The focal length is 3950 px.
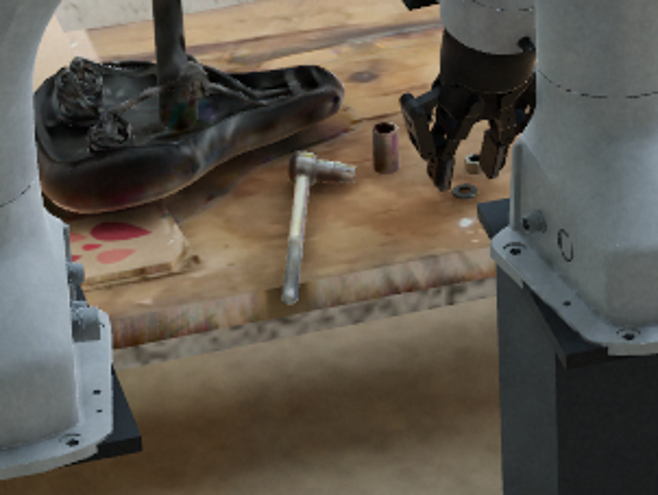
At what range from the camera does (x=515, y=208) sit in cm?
274.2

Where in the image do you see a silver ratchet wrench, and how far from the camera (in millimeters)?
(299,164), 3189 millimeters

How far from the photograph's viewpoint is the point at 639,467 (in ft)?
9.141

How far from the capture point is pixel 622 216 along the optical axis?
8.648 ft

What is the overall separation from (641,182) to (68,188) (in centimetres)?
65.3

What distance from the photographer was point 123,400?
2.607 metres

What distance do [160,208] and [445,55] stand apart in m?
0.275

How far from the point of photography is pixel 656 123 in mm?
2655

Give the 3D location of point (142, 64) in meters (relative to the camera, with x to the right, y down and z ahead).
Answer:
(-0.154, -0.152, 3.272)

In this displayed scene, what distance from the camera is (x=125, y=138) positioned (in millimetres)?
3171

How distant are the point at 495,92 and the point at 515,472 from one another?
0.332m

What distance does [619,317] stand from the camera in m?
2.644

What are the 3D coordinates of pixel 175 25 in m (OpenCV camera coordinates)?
(-0.124, -0.179, 3.182)

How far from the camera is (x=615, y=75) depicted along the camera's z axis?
2.634 meters

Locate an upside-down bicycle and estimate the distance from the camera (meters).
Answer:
(192, 129), 3.242 meters

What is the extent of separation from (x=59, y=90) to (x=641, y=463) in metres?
0.678
